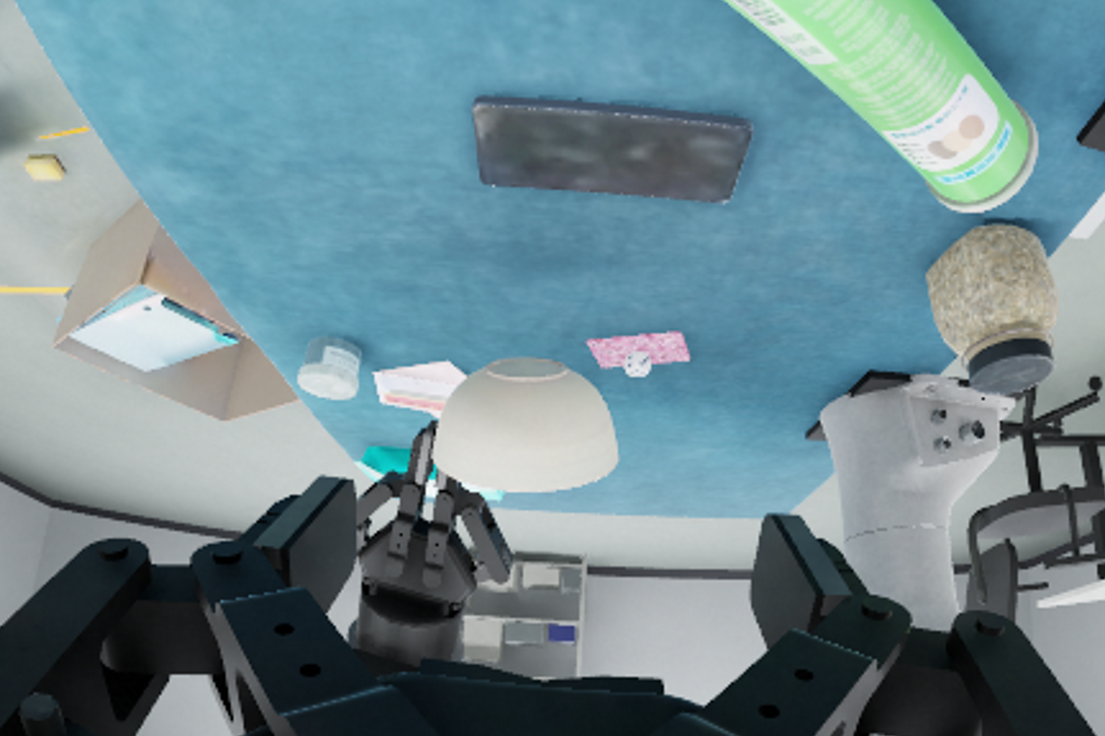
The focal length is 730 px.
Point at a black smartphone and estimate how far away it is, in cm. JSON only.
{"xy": [508, 142], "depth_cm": 40.5}
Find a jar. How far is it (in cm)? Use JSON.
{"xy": [965, 280], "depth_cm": 43.8}
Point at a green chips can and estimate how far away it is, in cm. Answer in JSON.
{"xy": [885, 24], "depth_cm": 24.5}
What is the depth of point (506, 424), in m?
0.396
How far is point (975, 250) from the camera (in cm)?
43.1
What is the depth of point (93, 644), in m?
0.079
